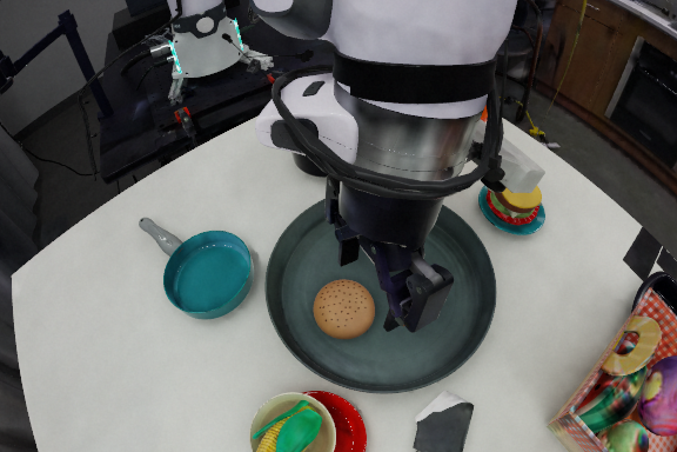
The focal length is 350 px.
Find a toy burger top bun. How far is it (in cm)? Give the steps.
Position in the image: (343, 297)
Opposite edges: (314, 308), (374, 308)
Apparent size = 374 − 314 = 60 px
Real size ≈ 6.4 cm
Distance from the camera = focal length × real size / apparent size = 350 × 6.4 / 60 = 37.3 cm
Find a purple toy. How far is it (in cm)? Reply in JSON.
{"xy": [658, 398], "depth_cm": 20.7}
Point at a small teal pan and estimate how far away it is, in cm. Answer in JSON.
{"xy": [199, 279], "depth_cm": 41.0}
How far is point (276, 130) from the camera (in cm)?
19.2
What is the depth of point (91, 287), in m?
0.407
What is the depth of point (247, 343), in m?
0.367
